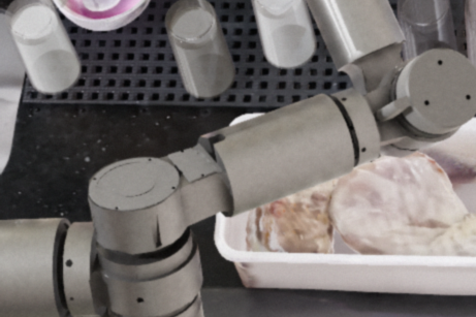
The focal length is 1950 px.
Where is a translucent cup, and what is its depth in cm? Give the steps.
Position in the image: (278, 29)
Opposite edges: (257, 24), (308, 11)
Apparent span = sqrt((308 - 257)^2 + (24 - 11)^2) = 53 px
True span: about 5.9 cm
Distance = focal length * true span / apparent span = 1950 * 5.9 / 53 = 217.1 cm
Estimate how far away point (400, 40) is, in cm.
186.1
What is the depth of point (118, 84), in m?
2.26
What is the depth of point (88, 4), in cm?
231.4
